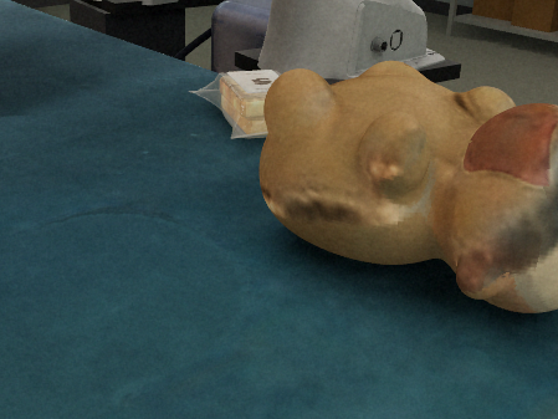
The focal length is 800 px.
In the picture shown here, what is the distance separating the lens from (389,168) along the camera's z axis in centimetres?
42.9

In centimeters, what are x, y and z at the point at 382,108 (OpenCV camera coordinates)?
(6.0, -5.9, 46.7)

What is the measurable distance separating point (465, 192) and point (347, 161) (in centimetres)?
6.7

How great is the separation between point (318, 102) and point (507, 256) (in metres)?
0.14

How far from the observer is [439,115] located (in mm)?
470

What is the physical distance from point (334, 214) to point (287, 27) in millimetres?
439

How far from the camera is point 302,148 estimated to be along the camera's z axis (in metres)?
0.47

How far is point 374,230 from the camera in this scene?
45.6 cm

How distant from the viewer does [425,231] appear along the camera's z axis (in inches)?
17.88

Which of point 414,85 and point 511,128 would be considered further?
point 414,85

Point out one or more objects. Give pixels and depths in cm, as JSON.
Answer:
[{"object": "tan toy animal", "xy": [474, 209], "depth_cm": 42.6}]

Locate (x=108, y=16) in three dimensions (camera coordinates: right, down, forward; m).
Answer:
(-0.259, -0.293, 1.197)

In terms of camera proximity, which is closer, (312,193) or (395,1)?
(312,193)

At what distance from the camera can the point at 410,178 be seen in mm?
429

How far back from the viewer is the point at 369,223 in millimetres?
454

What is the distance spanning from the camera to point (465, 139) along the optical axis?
0.45 metres

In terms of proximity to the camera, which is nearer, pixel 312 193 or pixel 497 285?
pixel 497 285

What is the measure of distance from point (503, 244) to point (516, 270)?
0.052 ft
